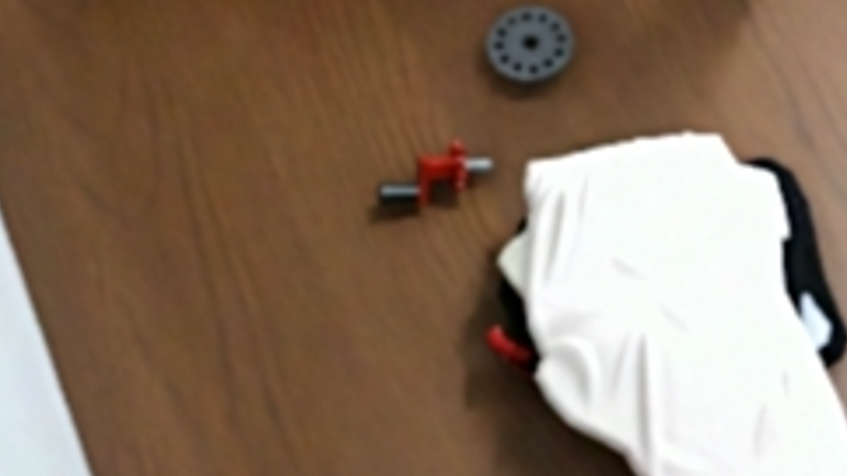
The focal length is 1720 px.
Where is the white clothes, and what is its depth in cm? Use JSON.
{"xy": [684, 243], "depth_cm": 120.2}
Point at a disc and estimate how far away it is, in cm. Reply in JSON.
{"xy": [523, 43], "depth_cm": 138.3}
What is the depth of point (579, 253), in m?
1.209
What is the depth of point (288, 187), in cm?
136.4
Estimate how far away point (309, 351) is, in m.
1.295
